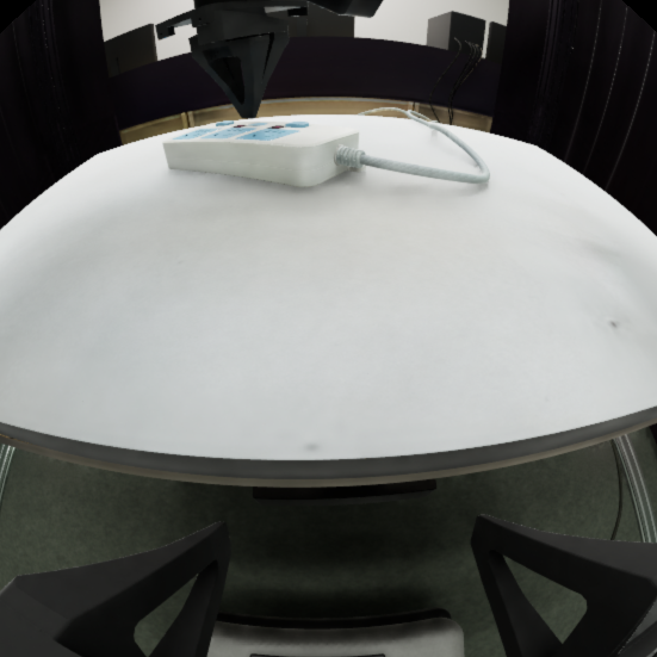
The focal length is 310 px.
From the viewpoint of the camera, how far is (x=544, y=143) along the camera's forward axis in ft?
3.14

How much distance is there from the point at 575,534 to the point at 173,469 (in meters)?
0.93

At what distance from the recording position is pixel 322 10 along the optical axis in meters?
1.02

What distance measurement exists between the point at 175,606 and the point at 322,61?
6.674ft

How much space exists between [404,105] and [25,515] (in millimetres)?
2307

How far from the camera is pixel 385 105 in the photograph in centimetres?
133.9

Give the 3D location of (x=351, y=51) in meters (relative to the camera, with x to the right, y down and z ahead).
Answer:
(0.106, -1.330, 1.088)

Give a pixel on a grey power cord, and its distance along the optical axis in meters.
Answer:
[434,174], 0.172 meters

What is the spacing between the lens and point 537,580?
44.1cm

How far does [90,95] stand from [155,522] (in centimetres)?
172.9

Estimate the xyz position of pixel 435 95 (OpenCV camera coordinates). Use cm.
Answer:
(55.2, -122.1, 125.4)

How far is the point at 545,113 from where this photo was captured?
34.04 inches

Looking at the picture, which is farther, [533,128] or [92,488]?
[533,128]

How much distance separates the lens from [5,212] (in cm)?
74.6

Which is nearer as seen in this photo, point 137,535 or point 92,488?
point 137,535

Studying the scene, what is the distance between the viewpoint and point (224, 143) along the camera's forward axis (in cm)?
18.3

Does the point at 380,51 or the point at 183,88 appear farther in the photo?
the point at 183,88

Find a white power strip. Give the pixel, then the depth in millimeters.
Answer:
(248,157), 182 millimeters

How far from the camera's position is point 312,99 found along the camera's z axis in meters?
1.31
